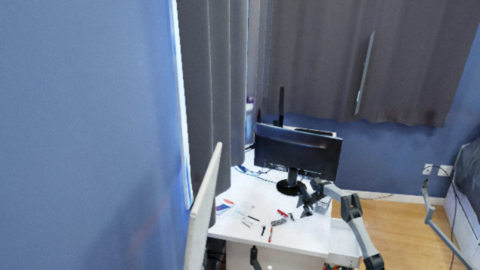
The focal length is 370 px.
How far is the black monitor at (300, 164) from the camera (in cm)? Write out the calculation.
Actual size ~ 56.3 cm
Edge pixels: (254, 155), (337, 171)
Apparent size = sqrt((337 - 254)**2 + (171 - 155)**2) = 85 px
Distance = focal length * actual size / apparent size = 370 * 56.3 / 85 = 245.1 cm
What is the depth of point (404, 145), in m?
3.399
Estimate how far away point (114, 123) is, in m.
1.109
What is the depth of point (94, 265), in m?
1.108
